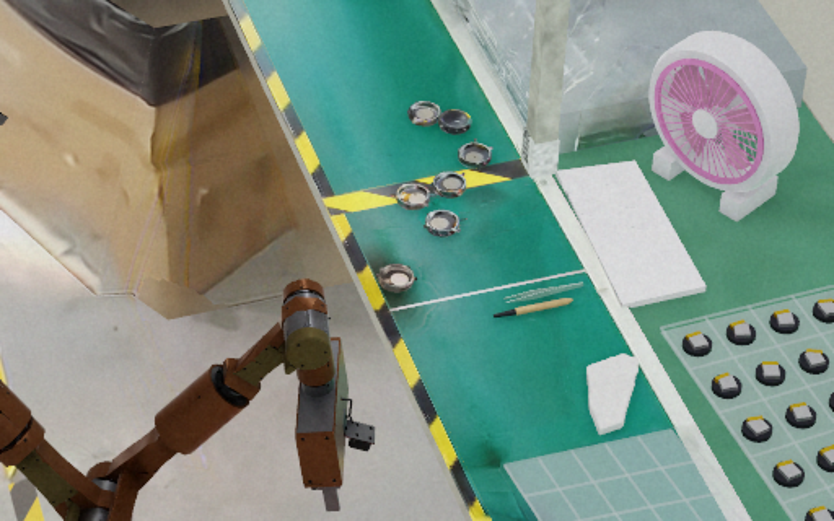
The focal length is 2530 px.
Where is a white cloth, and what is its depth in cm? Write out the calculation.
Location: (606, 394)
Opposite edges: (588, 394), (631, 394)
Span in the image = 631 - 588 = 43 px
True span: about 5.6 cm
Depth = focal length * true span / span in the image = 2530 * 5.6 / 43 = 329.5 cm
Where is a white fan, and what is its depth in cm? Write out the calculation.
Location: (756, 85)
Opposite edges: (651, 76), (791, 161)
Span in the image = sqrt((791 - 651)^2 + (161 - 76)^2) = 164 px
True span: about 22.9 cm
Depth = focal length * true span / span in the image = 2530 * 22.9 / 164 = 353.3 cm
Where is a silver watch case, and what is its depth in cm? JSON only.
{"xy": [395, 275], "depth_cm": 342.5}
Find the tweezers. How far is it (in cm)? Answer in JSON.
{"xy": [551, 292], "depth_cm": 340.9}
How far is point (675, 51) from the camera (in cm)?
348.6
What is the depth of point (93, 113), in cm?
424.5
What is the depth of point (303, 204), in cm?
437.3
